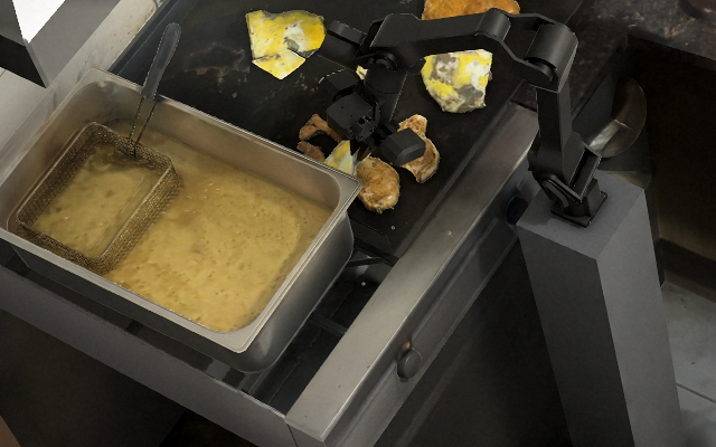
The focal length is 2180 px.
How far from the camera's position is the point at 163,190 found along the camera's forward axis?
131.56 inches

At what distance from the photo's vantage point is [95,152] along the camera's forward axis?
134.26 inches

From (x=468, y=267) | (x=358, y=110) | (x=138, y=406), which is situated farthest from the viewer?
(x=138, y=406)

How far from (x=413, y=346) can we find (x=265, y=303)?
0.850ft

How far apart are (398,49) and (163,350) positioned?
0.652 m

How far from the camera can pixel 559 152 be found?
3.112m

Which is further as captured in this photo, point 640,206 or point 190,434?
point 190,434

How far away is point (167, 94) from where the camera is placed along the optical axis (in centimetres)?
353.3

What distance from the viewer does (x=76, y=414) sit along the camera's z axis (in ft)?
12.908

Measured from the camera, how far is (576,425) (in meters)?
3.753

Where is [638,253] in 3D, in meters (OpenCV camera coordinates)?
(0.428, 0.045, 3.334)

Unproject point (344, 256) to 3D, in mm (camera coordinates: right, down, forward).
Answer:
(-21, 49, 3229)

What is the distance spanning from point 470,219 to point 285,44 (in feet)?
1.551

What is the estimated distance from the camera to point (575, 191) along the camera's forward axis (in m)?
3.165

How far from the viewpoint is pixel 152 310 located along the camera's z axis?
10.213 ft

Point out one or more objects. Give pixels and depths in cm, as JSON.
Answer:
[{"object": "wire fry basket", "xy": [151, 78], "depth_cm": 332.7}]

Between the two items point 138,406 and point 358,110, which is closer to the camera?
point 358,110

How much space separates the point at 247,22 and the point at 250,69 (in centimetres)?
9.7
